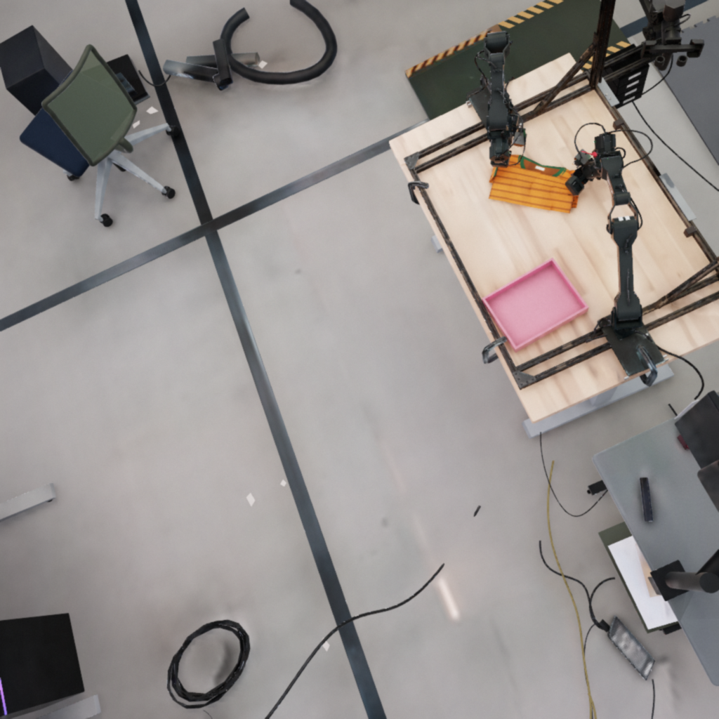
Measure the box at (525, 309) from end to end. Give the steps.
Real size ≈ 28.7 cm
Opposite edges: (497, 326), (571, 283)
Size in pixels = sqrt((571 - 497)^2 + (326 - 283)^2) = 86 px
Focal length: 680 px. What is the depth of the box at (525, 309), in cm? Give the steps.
Distance = focal length * real size / size in pixels = 680 * 28.7 / 86 = 226.9 cm
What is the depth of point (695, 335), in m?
2.189
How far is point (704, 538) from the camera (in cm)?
182.9
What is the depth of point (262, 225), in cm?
359.5
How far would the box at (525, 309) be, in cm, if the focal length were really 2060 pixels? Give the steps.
Distance = focal length * real size / size in pixels = 2060 * 28.7 / 86 = 687.5 cm
